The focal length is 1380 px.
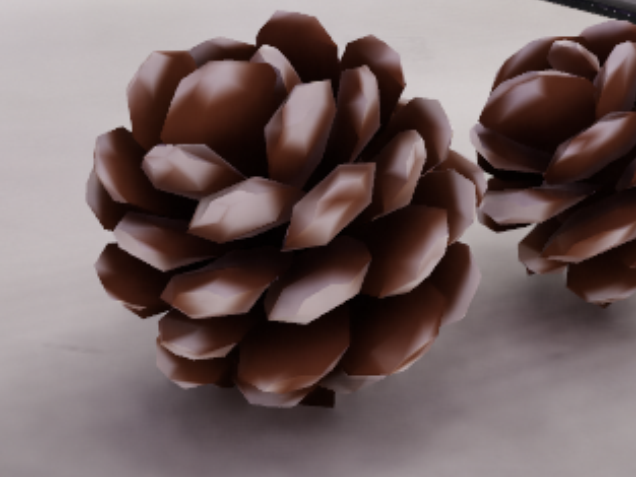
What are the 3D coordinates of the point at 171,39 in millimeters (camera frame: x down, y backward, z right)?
(-47, -327, -34)

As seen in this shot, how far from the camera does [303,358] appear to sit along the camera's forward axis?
0.134 metres

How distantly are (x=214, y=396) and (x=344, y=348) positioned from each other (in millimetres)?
24

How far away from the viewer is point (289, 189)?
13.0 centimetres

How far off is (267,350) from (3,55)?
0.626 ft

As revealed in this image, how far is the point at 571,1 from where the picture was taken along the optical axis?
15.37 inches

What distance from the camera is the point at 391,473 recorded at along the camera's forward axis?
13.8 centimetres

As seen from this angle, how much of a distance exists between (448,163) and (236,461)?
0.132ft

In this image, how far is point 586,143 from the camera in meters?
0.158

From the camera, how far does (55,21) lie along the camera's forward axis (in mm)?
345

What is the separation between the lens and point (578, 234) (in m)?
0.159

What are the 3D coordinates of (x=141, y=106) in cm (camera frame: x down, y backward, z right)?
(-1.3, -13.6, -1.7)

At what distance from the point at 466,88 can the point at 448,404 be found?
143 millimetres

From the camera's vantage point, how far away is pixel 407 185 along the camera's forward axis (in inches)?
5.27
